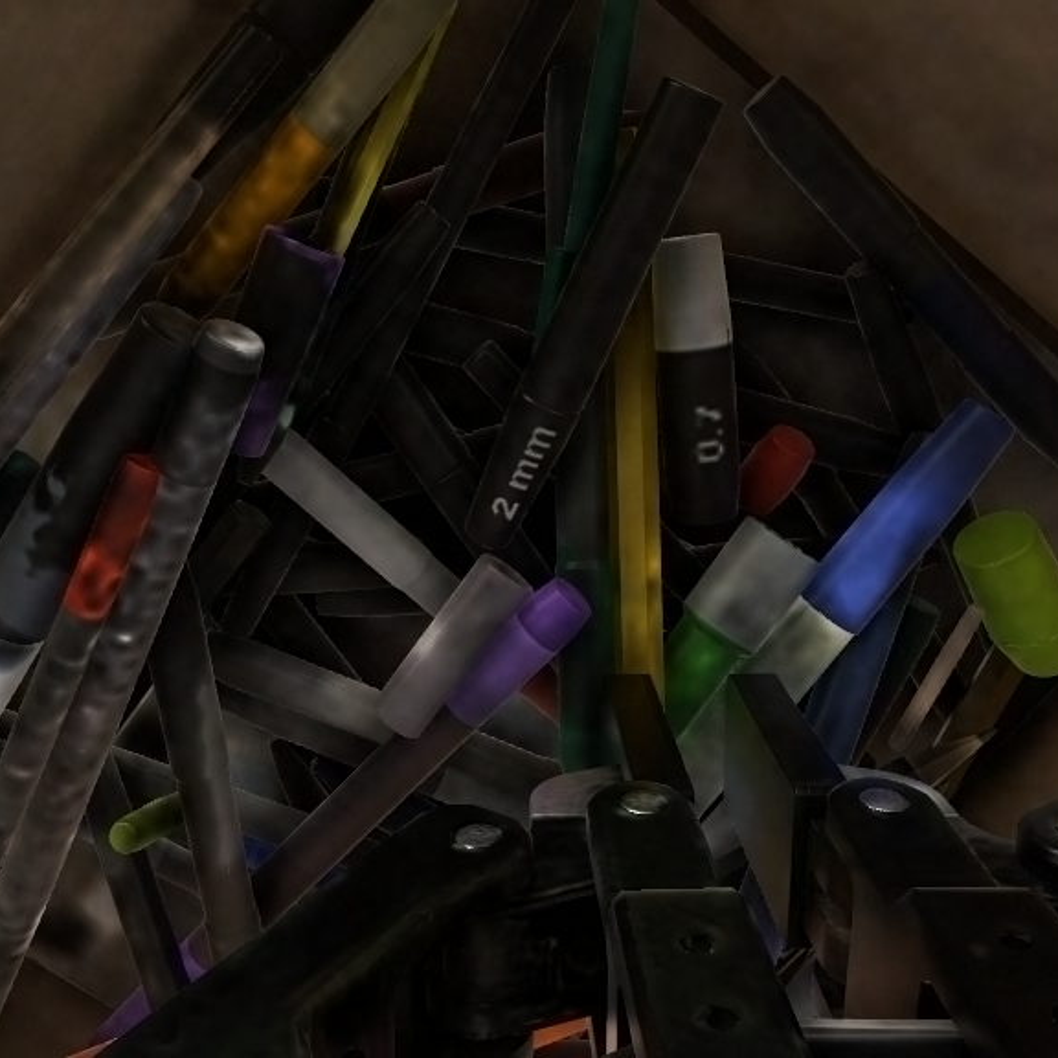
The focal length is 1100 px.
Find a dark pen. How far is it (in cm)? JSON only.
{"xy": [186, 667], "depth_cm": 16.1}
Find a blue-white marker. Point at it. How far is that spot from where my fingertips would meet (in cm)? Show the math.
Where the fingertips would meet: pixel (686, 736), depth ≈ 16.6 cm
Blue-white marker: pixel (967, 450), depth ≈ 16.2 cm
Forward = object depth - fingertip depth = 16.2 - 16.6 = -0.4 cm
Right of the fingertips ≈ 4.0 cm
Down from the fingertips ≈ -4.3 cm
Straight-line distance = √(forward² + right² + down²) = √((-0.4)² + 4.0² + (-4.3)²) = 5.9 cm
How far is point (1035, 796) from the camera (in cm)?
20.7
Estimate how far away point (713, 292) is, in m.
0.166
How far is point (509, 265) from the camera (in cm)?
19.6
